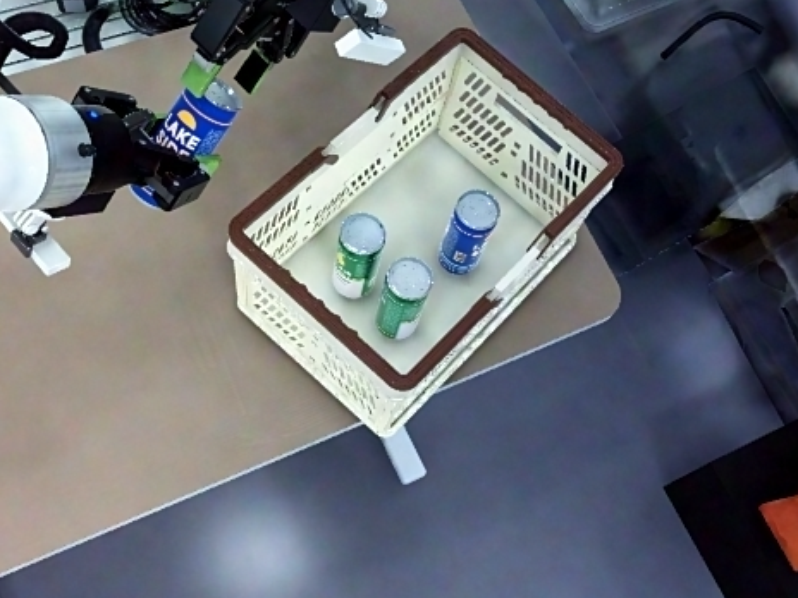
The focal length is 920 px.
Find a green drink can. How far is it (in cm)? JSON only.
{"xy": [363, 265], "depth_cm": 104.9}
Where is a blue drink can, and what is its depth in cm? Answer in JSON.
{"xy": [458, 256], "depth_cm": 112.7}
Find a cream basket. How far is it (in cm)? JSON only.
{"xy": [432, 351], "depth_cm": 92.0}
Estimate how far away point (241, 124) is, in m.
1.214
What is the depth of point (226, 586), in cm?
185.0
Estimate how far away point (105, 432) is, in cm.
104.4
